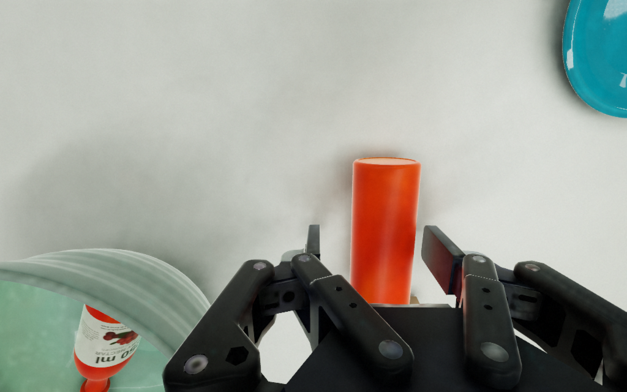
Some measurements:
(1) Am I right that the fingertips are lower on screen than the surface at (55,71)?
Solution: yes
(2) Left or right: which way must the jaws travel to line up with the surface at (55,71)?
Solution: left
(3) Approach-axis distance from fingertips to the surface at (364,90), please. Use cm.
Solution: 1.3
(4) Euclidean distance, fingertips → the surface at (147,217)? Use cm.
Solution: 14.6
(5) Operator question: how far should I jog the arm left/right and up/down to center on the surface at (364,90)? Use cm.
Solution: 0.6 to the left / 8.4 up
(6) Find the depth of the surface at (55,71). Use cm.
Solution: 16.4
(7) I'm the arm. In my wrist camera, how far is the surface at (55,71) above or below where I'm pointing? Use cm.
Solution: 9.4 up
